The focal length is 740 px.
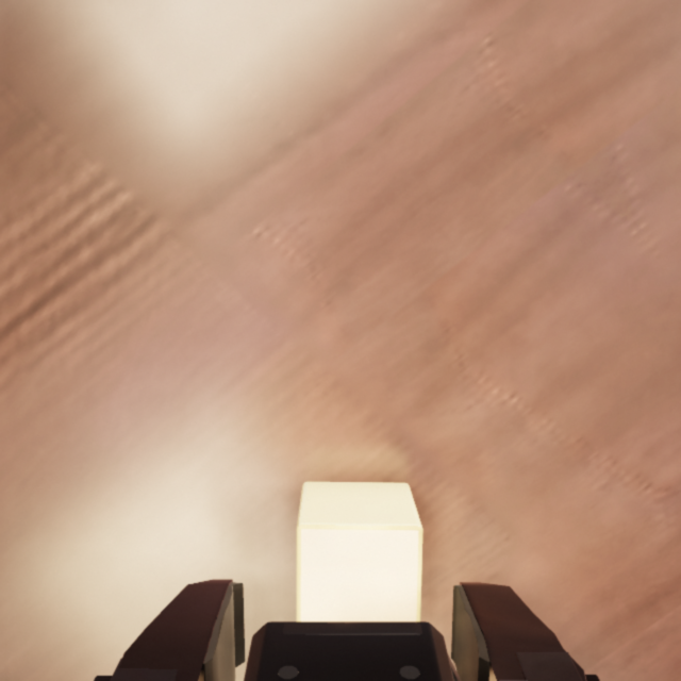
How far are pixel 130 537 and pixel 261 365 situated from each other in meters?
0.059

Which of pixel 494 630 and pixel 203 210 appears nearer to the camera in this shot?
pixel 494 630

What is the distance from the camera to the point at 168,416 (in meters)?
0.191

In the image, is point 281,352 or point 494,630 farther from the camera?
point 281,352

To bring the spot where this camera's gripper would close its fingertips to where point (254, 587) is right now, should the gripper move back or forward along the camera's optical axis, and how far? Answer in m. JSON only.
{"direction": "forward", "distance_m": 0.023}

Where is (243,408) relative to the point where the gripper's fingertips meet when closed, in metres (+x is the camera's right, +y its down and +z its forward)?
(-0.026, -0.047, 0.015)

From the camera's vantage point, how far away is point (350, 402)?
19.0 centimetres

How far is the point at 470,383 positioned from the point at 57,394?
10.6 cm

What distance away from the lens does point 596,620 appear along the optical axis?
20.0 cm

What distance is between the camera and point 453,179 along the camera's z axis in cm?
18.1

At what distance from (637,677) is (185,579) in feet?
0.415

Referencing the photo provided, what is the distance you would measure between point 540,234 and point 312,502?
0.086 m

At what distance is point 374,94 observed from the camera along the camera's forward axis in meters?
0.177

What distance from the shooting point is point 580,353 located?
0.188 m

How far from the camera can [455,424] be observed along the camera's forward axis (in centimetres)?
19.1

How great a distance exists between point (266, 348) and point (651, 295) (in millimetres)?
98

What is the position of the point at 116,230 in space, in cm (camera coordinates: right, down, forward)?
(-5.5, -2.7, 18.3)

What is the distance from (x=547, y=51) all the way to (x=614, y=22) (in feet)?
0.055

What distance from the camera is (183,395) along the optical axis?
0.190 m

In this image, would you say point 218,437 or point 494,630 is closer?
point 494,630

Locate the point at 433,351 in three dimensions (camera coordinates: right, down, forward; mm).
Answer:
(24, 3, 188)

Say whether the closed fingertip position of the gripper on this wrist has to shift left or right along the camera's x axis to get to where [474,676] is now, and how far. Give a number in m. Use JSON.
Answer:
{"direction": "right", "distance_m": 0.025}

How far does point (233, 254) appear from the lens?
184mm

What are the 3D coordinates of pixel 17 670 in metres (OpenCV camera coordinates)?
(-0.089, 0.091, 0.204)

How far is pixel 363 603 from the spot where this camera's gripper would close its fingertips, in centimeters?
0.9
